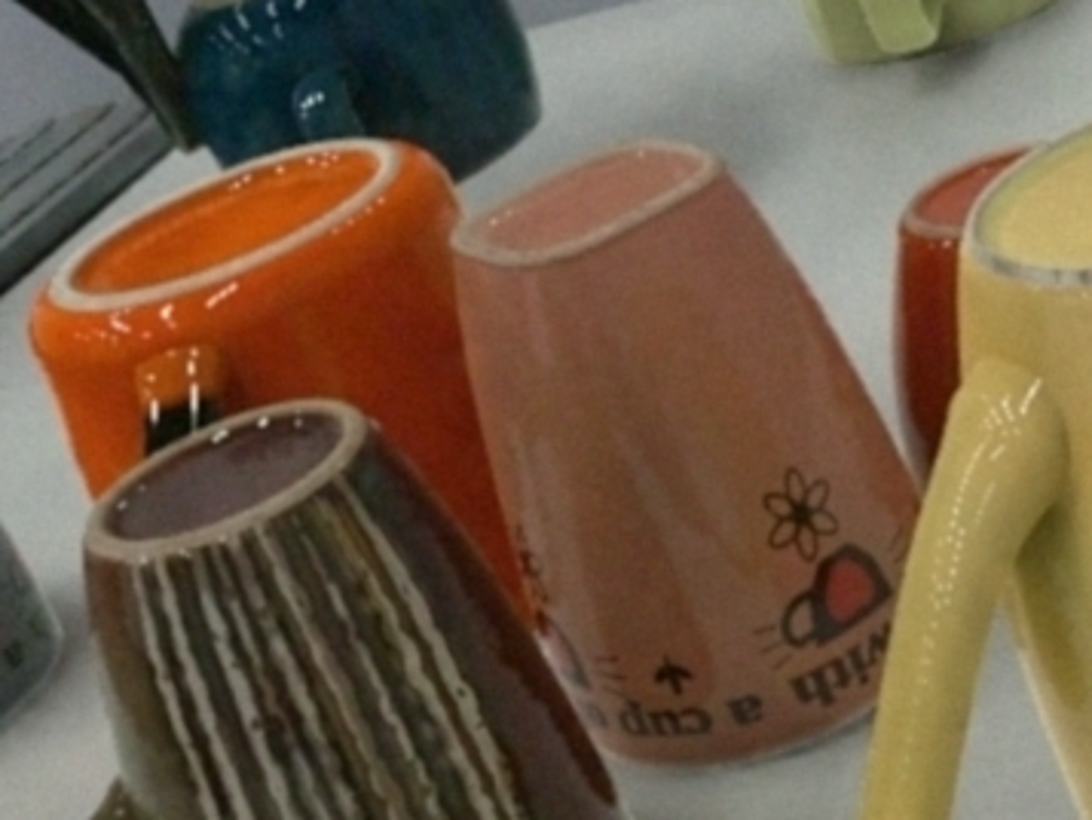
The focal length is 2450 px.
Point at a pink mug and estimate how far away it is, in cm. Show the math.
Position in the image: (695, 546)
Edge pixels: (559, 168), (805, 742)
Apparent size = √((805 − 559)² + (742 − 168)²) = 624 px
Physical size ≈ 10.3 cm
Distance from the camera = focal length × physical size / apparent size = 2450 × 10.3 / 624 = 40.4 cm
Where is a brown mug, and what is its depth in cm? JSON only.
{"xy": [264, 647], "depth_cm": 32.0}
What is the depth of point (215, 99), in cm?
60.4
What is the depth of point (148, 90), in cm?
62.6
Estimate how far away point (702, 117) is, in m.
0.734
